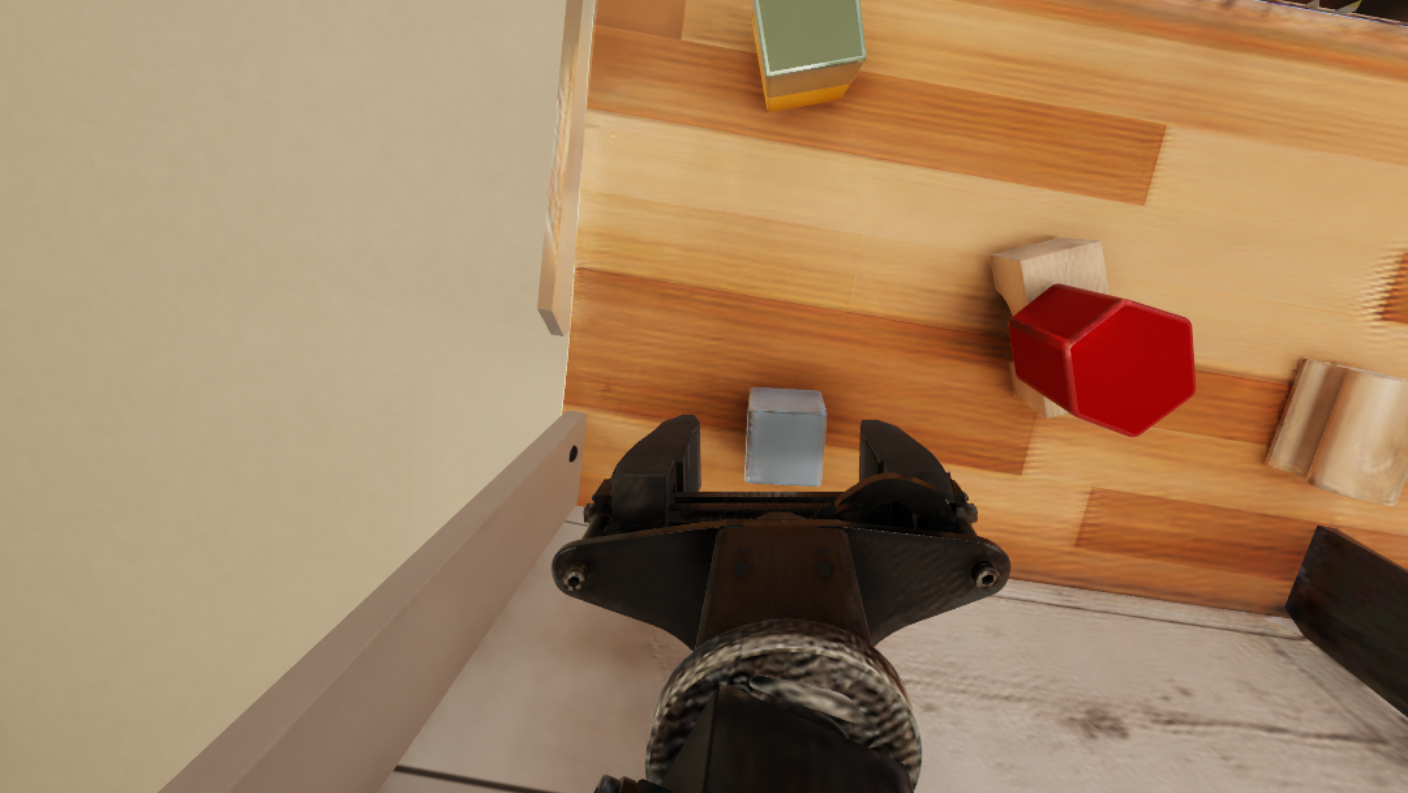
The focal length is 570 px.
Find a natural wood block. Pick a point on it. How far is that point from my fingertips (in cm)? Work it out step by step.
Where the fingertips would meet: at (779, 454), depth ≈ 19.1 cm
Natural wood block: at (1379, 434), depth ≈ 21.3 cm
Ahead = object depth − fingertip depth = 21.3 − 19.1 = 2.2 cm
Right of the fingertips ≈ 22.5 cm
Down from the fingertips ≈ -0.2 cm
Total distance = √(ahead² + right² + down²) = √(2.2² + 22.5² + (-0.2)²) = 22.6 cm
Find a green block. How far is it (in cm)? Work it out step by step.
Location: (812, 22)
Edges: (756, 31), (861, 14)
Size in the image = √((861 − 756)² + (31 − 14)²) = 106 px
Real size ≈ 3.0 cm
Depth = focal length × real size ÷ size in the image = 570 × 3.0 ÷ 106 = 16.1 cm
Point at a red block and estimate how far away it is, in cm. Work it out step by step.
Location: (1097, 348)
Edges: (1082, 419), (1120, 297)
Size in the image = √((1120 − 1082)² + (419 − 297)²) = 128 px
Real size ≈ 3.7 cm
Depth = focal length × real size ÷ size in the image = 570 × 3.7 ÷ 128 = 16.5 cm
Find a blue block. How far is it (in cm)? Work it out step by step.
Location: (780, 445)
Edges: (783, 484), (788, 388)
Size in the image = √((788 − 783)² + (484 − 388)²) = 96 px
Real size ≈ 3.9 cm
Depth = focal length × real size ÷ size in the image = 570 × 3.9 ÷ 96 = 23.2 cm
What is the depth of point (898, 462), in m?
0.151
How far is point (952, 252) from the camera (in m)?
0.230
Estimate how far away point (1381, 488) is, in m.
0.215
